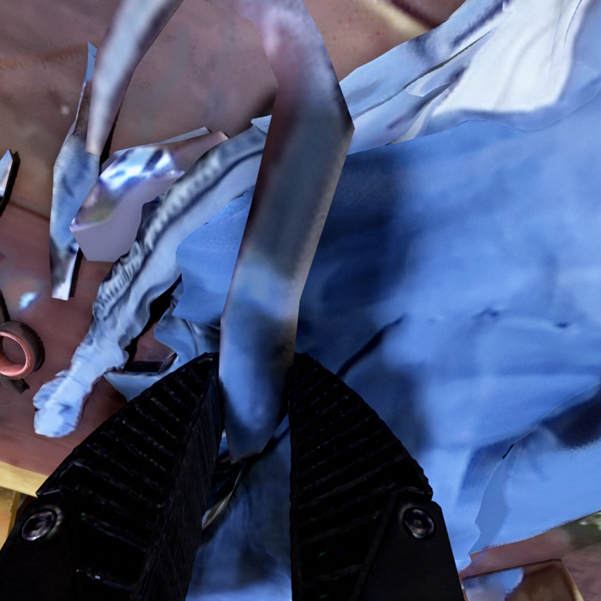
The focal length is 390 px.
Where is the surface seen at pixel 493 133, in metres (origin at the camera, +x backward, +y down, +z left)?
(-0.148, -0.064, -0.074)

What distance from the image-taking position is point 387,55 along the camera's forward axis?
5.18 inches

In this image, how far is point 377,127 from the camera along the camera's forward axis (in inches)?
5.91

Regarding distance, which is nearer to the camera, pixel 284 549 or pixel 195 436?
pixel 195 436

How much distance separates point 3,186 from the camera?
0.577 ft

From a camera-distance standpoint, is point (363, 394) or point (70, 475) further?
point (363, 394)

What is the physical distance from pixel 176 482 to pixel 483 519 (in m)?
0.208

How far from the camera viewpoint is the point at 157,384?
0.311 ft

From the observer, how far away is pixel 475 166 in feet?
0.507

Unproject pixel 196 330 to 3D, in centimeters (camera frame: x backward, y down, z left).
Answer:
(-16.5, 1.3, 4.4)

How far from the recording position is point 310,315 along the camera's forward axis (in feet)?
0.519

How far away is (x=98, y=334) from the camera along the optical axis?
206 millimetres

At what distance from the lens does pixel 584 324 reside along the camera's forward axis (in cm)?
15.8

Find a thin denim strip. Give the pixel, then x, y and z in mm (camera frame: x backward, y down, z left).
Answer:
(260,358), at (-99, 15, 10)

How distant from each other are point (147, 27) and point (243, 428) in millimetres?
98

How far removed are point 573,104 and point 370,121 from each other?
7.4 cm

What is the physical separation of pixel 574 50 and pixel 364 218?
0.092m

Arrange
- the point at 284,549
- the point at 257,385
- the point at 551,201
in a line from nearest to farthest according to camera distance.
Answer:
the point at 257,385, the point at 551,201, the point at 284,549
